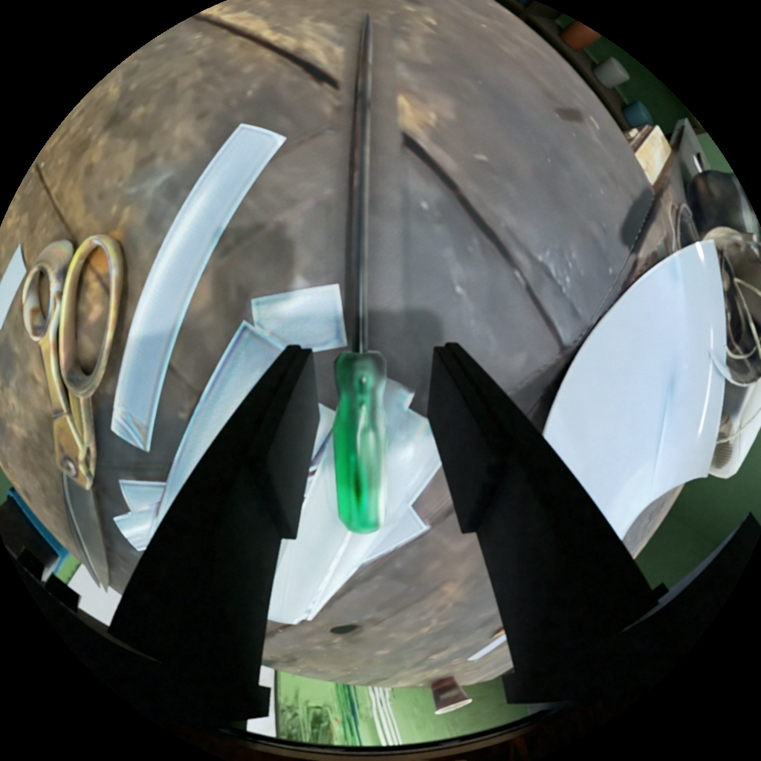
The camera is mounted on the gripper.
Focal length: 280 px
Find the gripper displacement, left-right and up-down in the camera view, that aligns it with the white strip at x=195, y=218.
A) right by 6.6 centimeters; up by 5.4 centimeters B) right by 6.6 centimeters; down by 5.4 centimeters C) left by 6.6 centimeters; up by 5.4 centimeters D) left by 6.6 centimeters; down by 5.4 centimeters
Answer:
C)
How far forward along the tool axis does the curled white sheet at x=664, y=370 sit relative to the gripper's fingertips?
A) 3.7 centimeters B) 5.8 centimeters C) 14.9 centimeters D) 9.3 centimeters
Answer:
B)
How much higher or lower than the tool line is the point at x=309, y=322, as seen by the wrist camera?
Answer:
Up by 0.9 centimeters.
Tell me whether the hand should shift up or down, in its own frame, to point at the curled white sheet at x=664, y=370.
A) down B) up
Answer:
A)
